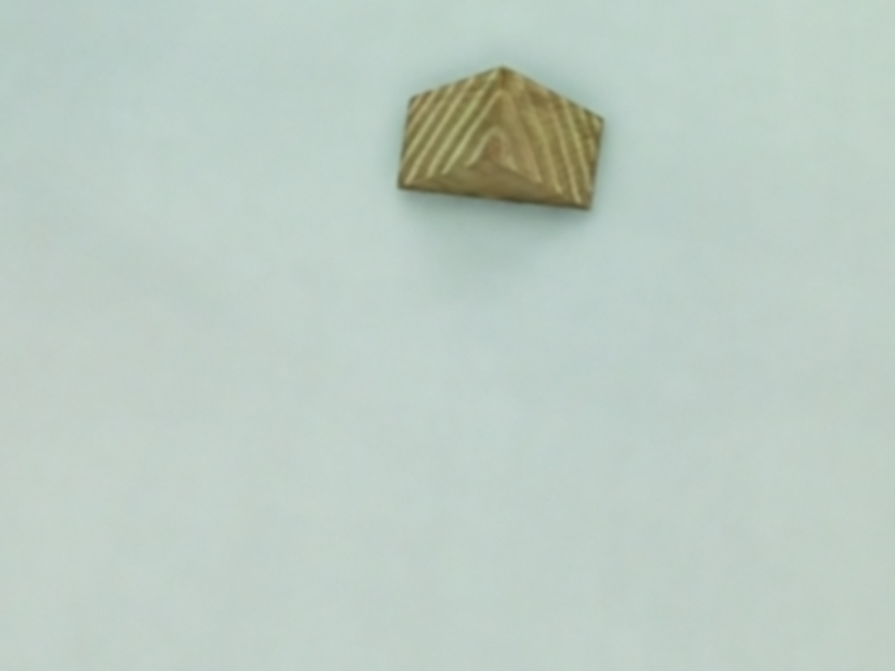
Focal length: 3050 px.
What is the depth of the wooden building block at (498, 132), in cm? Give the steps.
True size ≈ 4.7 cm
Edges: (406, 122), (600, 144)
Size in the image = √((600 − 406)² + (144 − 122)²) = 195 px
Distance from the camera = focal length × true size ÷ size in the image = 3050 × 4.7 ÷ 195 = 73.5 cm
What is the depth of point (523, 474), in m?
0.706
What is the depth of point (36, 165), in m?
0.744
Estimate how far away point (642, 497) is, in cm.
70.1
